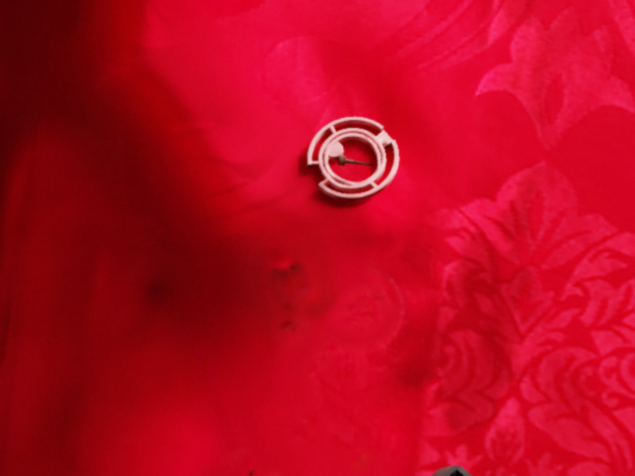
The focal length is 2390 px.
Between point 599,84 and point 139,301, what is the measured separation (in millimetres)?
173

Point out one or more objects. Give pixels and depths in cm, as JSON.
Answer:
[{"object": "white movement ring", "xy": [337, 137], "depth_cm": 80.4}]

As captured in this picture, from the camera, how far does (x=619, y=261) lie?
0.781 metres

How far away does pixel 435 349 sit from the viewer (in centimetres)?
77.1

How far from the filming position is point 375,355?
2.535 feet

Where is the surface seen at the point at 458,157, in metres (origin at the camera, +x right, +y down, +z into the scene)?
(0.047, -0.027, 0.800)

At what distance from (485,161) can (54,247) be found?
0.484 feet

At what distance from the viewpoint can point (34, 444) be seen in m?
0.769

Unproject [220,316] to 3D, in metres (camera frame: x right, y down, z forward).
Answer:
(-0.032, 0.026, 0.783)

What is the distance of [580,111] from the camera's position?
31.76 inches

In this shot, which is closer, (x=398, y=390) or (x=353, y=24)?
(x=398, y=390)

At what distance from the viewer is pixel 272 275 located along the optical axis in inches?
30.99

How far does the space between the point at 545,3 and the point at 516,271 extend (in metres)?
0.103

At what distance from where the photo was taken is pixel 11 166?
32.09 inches

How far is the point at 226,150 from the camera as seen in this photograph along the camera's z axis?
0.810 m

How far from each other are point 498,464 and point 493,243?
7.7cm

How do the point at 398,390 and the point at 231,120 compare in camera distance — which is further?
the point at 231,120
